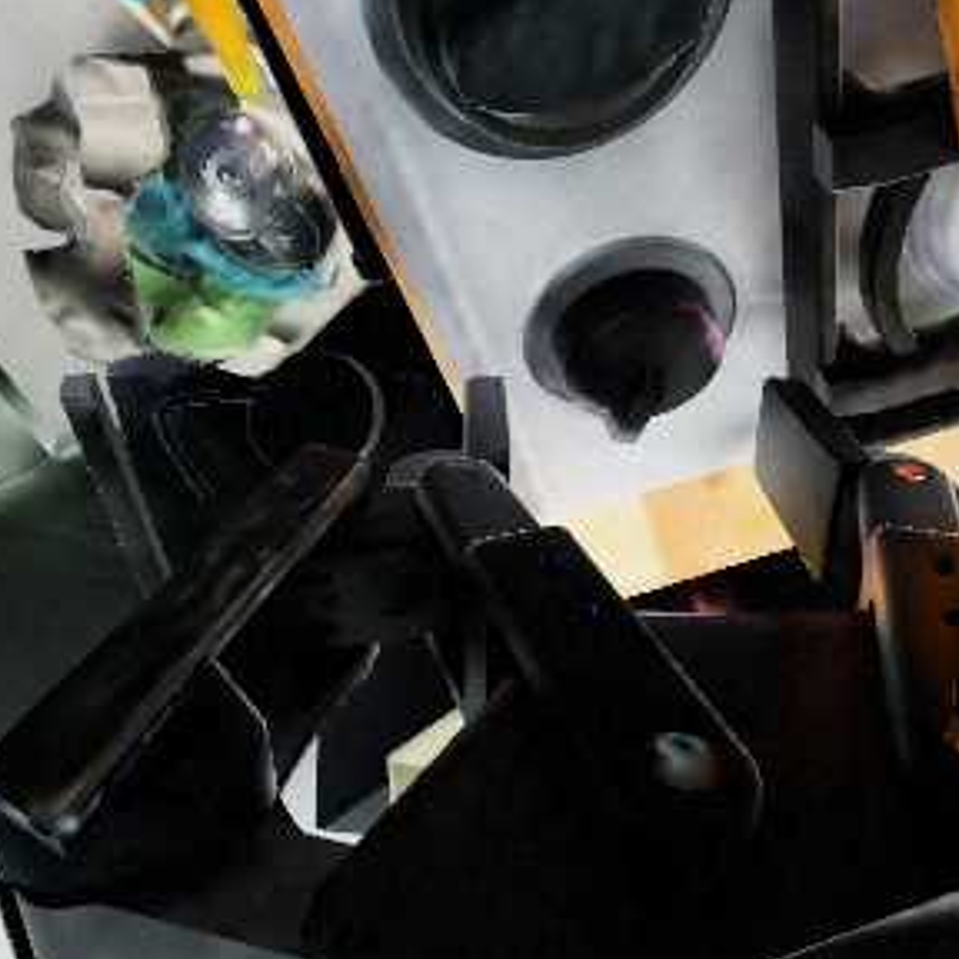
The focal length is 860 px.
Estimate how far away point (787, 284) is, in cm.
19.0
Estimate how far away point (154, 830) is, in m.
0.069
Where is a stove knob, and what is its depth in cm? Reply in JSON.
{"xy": [670, 324], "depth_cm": 17.4}
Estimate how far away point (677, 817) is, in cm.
6.4
